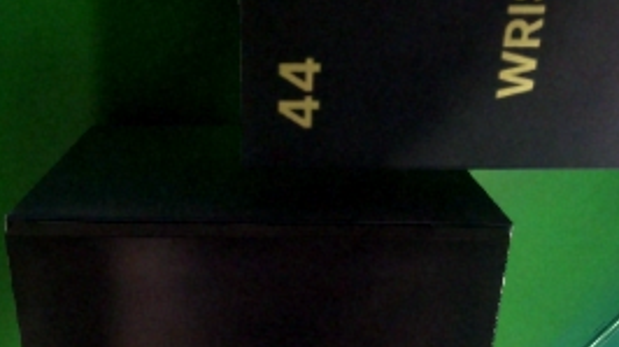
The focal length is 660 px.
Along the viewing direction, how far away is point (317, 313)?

12.2 cm

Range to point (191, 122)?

18.4 cm

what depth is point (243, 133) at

11.7 cm

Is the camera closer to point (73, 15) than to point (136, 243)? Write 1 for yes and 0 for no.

0

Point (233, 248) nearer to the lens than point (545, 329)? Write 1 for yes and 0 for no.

1

